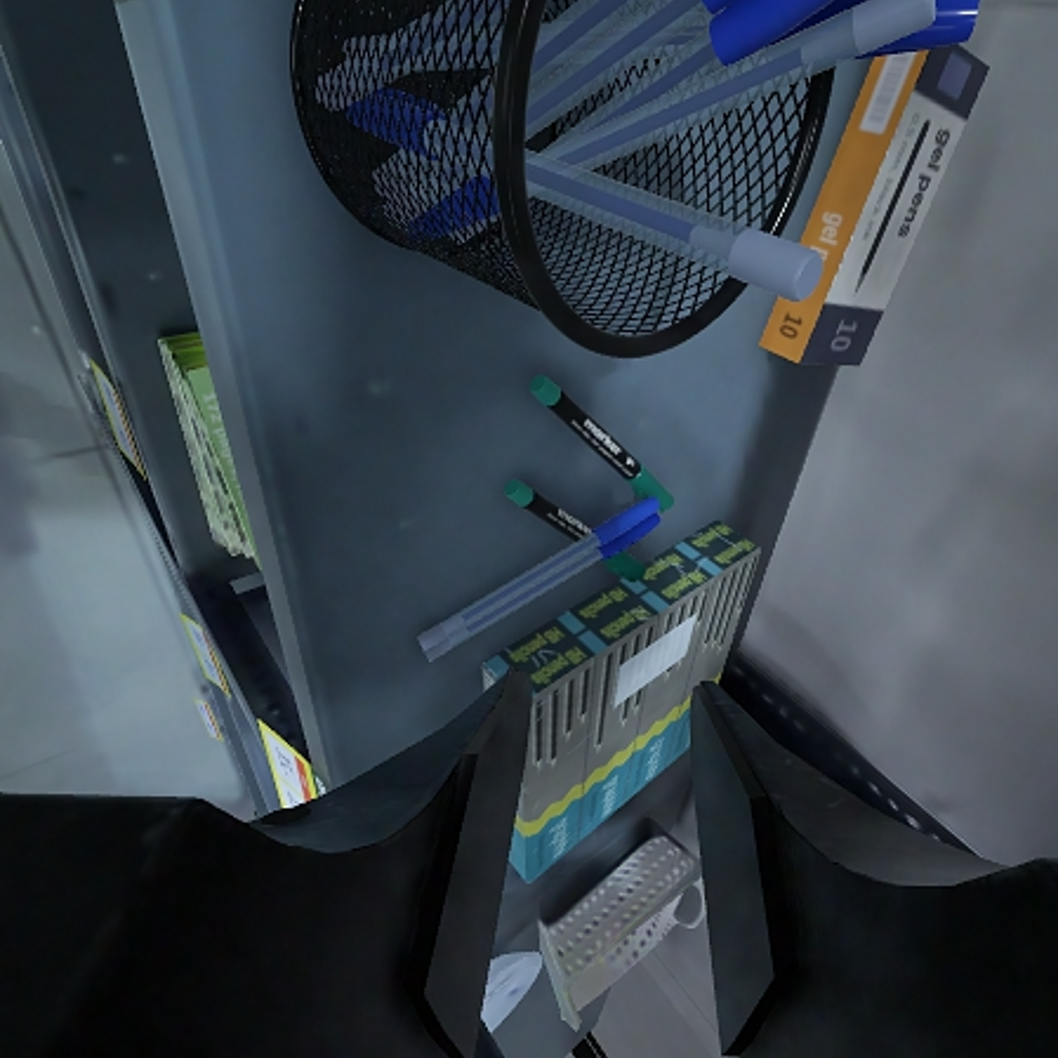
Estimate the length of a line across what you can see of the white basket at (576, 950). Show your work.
Real span ≈ 18.8 cm
Edge pixels: (549, 972), (687, 850)
Span in the image = sqrt((687 - 549)^2 + (972 - 850)^2) = 184 px
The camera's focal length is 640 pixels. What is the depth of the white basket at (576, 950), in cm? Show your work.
Depth = focal length * real span / span in the image = 640 * 18.8 / 184 = 65.4 cm
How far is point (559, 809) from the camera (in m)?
0.43
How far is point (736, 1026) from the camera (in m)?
0.09
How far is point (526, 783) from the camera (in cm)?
37.8
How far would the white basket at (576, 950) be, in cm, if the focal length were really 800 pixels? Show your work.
Depth = focal length * real span / span in the image = 800 * 18.8 / 184 = 81.7 cm
